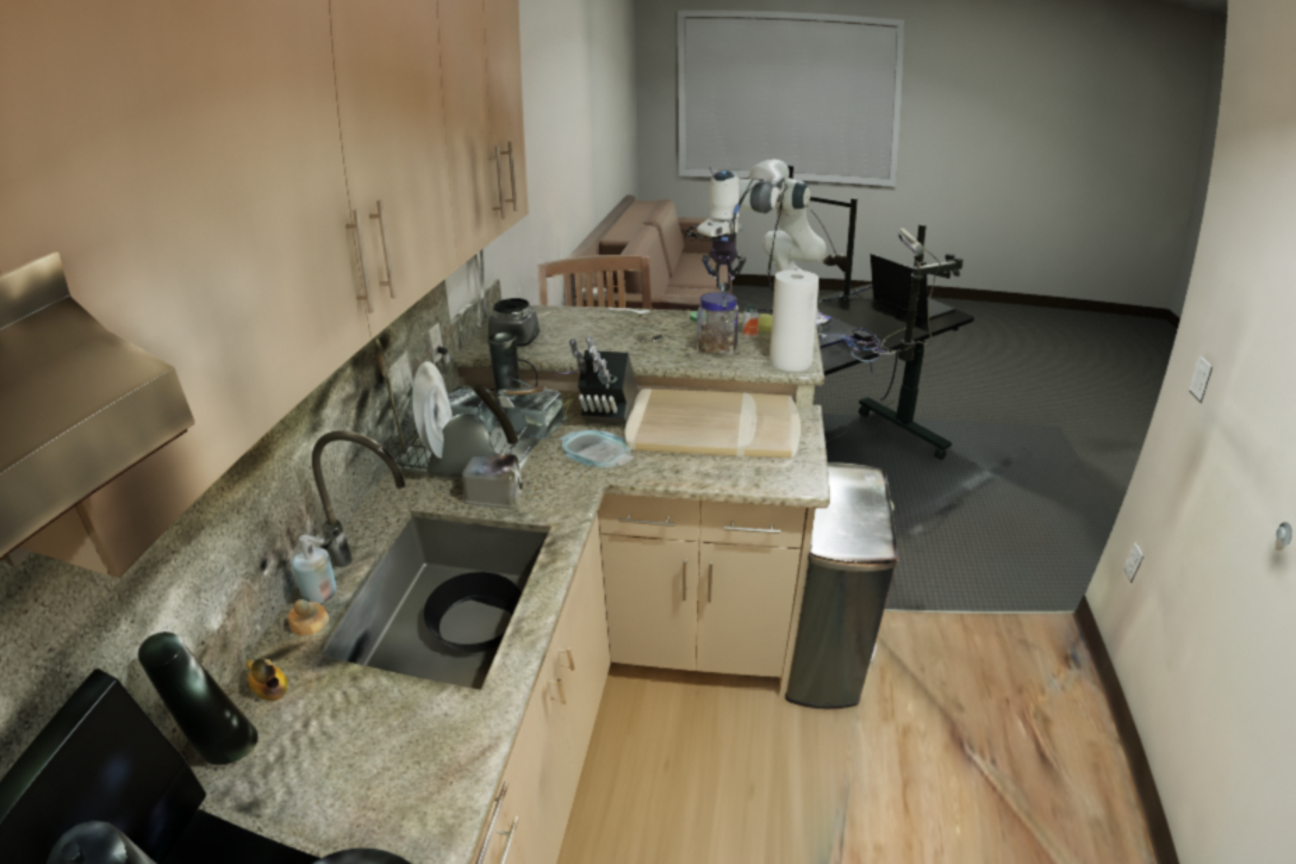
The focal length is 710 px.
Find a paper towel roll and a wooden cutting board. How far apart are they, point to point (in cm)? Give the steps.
Paper towel roll: pixel (805, 284), depth: about 198.1 cm
Wooden cutting board: pixel (776, 434), depth: about 194.7 cm
Offset across the image: about 43.7 cm
Depth offset = 198.1 - 194.7 = 3.4 cm
Total distance = sqrt(offset across the image^2 + depth offset^2) = sqrt(43.7^2 + 3.4^2) = 43.8 cm
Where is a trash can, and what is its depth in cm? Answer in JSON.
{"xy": [840, 670], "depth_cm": 200.7}
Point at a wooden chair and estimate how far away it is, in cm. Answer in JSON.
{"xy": [599, 261], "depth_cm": 294.5}
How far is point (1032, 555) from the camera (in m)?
2.698
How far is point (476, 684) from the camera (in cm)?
143.0
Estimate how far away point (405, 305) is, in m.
1.305
